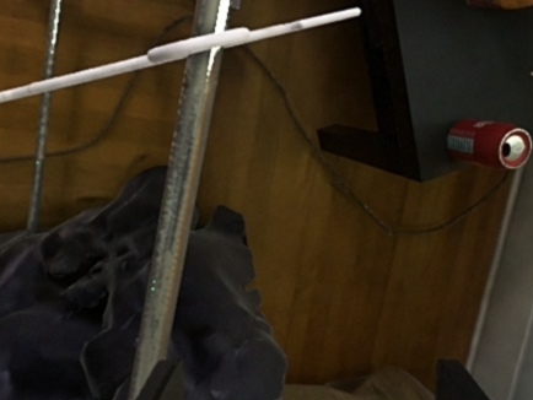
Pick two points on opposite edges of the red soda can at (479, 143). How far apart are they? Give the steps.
True size ≈ 12.2 cm
Edge pixels: (447, 140), (530, 149)
Apparent size = √((530 - 447)² + (149 - 140)²) = 83 px
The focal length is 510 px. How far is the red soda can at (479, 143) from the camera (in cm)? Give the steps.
Distance from the camera = focal length · true size / apparent size = 510 · 12.2 / 83 = 75.0 cm
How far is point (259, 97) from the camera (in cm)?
114.8
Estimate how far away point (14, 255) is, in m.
0.83
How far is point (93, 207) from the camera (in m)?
1.06
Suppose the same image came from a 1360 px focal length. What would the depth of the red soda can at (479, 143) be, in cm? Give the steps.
Distance from the camera = focal length · true size / apparent size = 1360 · 12.2 / 83 = 199.9 cm
